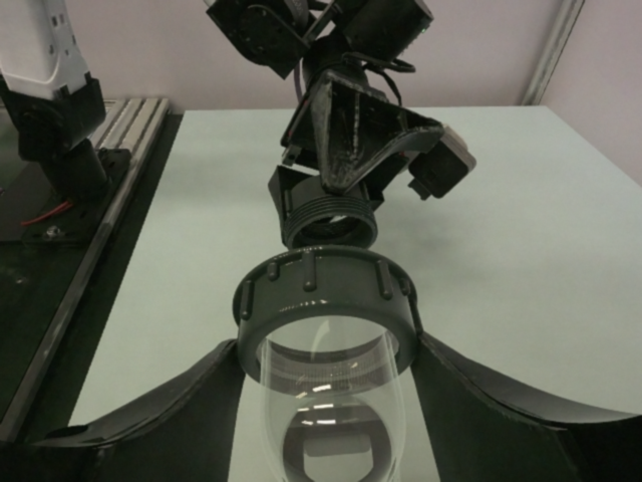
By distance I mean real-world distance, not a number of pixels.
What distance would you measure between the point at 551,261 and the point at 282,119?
1.572ft

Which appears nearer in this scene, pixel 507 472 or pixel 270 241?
pixel 507 472

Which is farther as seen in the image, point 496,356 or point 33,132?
point 33,132

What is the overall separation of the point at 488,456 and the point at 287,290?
6.4 cm

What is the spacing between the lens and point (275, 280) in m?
0.117

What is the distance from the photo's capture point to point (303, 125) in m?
0.263

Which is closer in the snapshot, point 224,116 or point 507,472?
point 507,472

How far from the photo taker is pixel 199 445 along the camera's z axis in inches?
3.72

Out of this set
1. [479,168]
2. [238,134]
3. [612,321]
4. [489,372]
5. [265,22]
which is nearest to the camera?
[489,372]

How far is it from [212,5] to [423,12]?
0.164 m

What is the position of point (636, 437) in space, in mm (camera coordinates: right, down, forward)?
(36, 22, 42)

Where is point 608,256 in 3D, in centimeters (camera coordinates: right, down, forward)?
(34.4, 1.9, 44.5)

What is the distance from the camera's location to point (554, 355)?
0.348 metres

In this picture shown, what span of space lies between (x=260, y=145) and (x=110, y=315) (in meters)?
0.350

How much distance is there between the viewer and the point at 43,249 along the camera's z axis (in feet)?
1.391

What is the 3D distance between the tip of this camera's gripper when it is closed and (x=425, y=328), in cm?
25.2

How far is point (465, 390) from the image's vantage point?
8.6 cm

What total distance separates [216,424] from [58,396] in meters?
0.306

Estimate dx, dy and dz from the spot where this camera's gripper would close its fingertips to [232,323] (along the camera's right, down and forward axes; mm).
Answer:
(-89, 47, 223)

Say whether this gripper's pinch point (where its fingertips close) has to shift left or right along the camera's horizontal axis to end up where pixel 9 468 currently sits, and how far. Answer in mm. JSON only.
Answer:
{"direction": "left", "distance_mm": 37}

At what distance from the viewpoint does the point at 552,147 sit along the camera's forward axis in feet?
2.068

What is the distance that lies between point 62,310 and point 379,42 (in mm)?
386

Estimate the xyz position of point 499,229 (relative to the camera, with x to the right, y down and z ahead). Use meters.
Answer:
(0.227, -0.015, 0.475)

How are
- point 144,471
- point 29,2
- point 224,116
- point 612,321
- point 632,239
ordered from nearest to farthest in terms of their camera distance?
point 144,471 < point 29,2 < point 612,321 < point 632,239 < point 224,116

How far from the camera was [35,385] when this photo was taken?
31.9cm

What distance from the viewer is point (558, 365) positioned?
342mm

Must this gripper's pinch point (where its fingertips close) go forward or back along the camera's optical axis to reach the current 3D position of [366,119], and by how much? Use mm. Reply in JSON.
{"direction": "forward", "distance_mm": 119}
